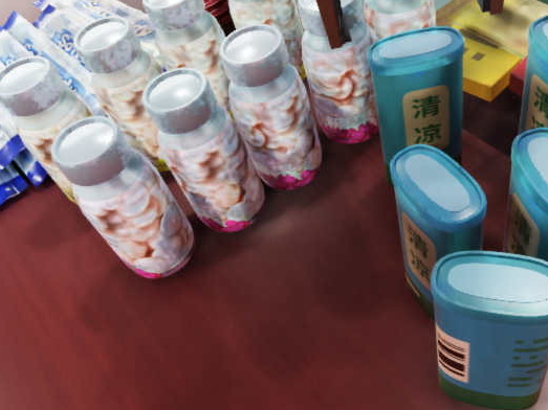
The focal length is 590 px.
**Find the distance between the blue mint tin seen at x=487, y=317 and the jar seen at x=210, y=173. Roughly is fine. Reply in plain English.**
Roughly 6 inches in a straight line.

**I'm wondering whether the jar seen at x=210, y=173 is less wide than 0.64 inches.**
No.

